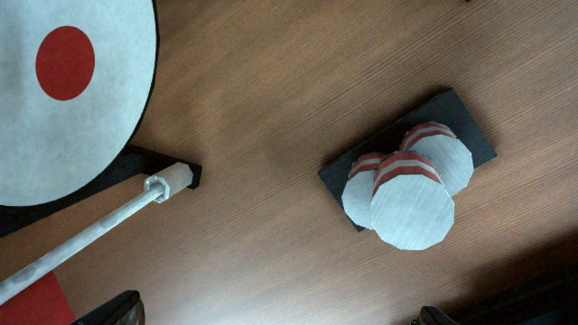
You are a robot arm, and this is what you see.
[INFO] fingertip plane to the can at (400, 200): 4.2in
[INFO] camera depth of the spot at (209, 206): 14.5in
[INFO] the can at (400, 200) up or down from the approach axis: down
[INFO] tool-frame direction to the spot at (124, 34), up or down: up
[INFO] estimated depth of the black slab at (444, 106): 11.3in
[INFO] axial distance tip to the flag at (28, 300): 3.2in
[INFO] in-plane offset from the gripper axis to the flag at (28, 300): left: 5.1in / down: 2.8in
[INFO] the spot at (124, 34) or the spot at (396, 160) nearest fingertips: the spot at (396, 160)
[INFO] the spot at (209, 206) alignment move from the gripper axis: left: 3.1in / down: 4.3in
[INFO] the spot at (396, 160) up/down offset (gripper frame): down: 0.7in
